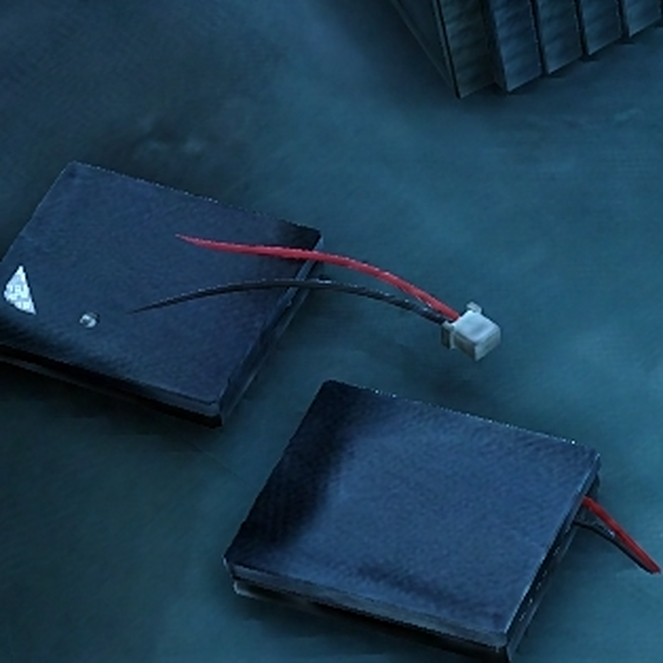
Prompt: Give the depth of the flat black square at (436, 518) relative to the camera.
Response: Its depth is about 54.4 centimetres.

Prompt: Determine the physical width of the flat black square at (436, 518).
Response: I'd put it at 3.2 centimetres.

